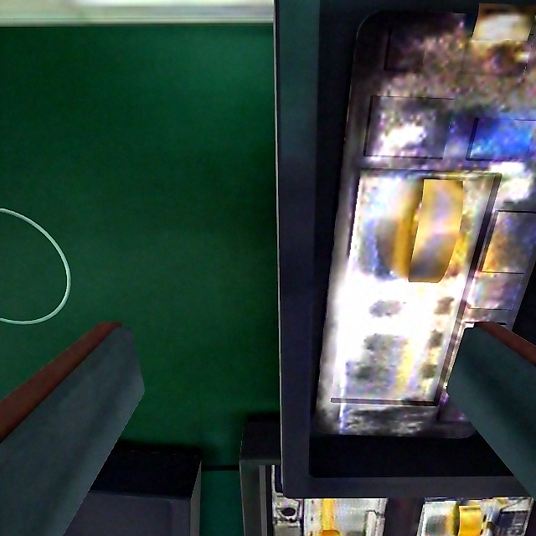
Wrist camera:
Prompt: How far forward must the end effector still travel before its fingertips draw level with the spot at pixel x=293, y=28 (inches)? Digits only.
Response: 0.8

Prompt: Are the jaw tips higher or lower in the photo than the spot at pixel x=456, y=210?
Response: Lower

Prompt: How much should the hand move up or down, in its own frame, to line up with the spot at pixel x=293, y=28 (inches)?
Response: up 3.0

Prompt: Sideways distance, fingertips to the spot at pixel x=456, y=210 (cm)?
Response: right 5.6

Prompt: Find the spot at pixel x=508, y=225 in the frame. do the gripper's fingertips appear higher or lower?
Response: Lower

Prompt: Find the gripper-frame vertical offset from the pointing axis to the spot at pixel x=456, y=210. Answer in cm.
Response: up 3.1

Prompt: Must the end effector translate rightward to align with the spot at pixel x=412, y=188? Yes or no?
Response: Yes

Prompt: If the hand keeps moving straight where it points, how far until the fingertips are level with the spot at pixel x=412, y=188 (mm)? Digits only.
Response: 31

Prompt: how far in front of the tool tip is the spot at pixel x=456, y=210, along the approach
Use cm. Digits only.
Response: 2.4

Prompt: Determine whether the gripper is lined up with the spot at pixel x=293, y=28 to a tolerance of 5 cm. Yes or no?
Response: No

